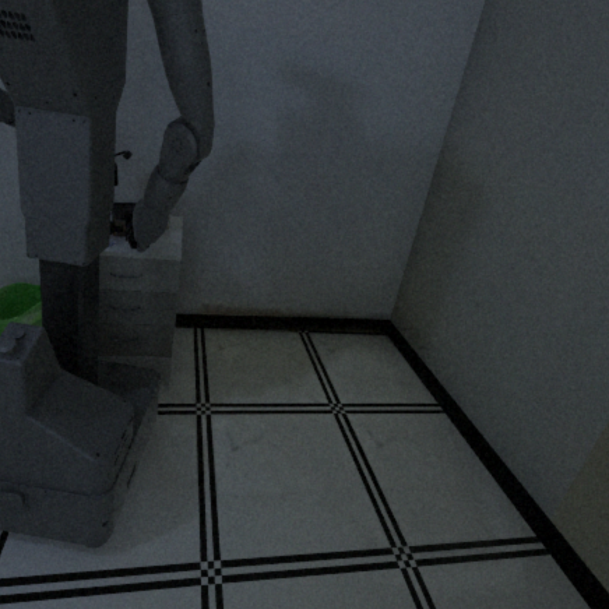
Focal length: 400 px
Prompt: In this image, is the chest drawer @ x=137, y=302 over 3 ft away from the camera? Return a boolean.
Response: true

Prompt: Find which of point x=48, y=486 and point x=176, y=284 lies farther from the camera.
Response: point x=176, y=284

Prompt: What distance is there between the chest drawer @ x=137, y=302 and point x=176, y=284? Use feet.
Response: 0.5

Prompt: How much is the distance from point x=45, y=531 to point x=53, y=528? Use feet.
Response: 0.1

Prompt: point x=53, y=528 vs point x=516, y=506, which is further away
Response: point x=516, y=506

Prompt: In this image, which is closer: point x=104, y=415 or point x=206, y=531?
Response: point x=104, y=415

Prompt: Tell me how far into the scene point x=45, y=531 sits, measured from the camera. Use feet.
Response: 3.7

